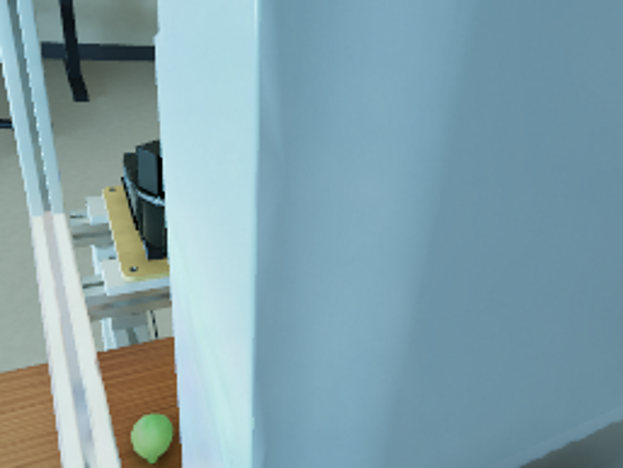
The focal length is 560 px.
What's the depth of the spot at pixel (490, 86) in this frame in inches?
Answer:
Approximately 7.2 inches.
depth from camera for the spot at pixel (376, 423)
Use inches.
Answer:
Approximately 10.0 inches.
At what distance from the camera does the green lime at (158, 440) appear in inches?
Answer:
Approximately 20.5 inches.
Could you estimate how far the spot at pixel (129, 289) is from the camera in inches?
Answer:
Approximately 26.2 inches.
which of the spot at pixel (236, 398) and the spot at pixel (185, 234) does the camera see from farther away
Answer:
The spot at pixel (185, 234).
